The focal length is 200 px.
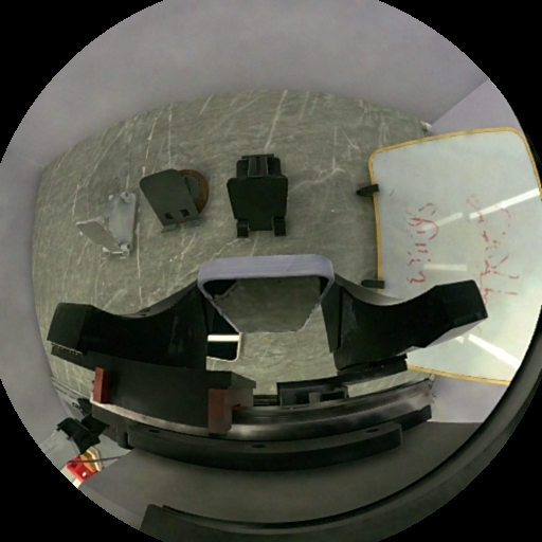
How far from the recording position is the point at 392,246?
0.262 m

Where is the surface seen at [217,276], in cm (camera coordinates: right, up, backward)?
(-2.6, -0.3, -9.5)

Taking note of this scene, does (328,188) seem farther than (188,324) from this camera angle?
Yes

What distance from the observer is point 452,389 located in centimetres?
28.0

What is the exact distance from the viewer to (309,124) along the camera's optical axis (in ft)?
0.961

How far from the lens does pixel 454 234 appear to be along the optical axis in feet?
0.602

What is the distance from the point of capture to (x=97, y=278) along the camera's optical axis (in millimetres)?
301

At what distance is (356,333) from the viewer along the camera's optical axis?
0.282 ft

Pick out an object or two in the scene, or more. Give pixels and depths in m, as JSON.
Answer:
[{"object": "black phone stand", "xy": [253, 202], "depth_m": 0.235}]

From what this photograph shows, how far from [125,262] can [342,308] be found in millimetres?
365

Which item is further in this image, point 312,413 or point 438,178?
point 438,178

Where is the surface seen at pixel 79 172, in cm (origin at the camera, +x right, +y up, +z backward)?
(-46.8, 24.3, -28.7)

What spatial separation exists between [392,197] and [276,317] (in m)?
0.250

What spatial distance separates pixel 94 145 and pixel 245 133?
39.2cm

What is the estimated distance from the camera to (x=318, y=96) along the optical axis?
11.38 inches

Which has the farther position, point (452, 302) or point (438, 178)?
point (438, 178)

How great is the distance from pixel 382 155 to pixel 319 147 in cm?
11.0

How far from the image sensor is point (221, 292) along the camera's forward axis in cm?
11.5
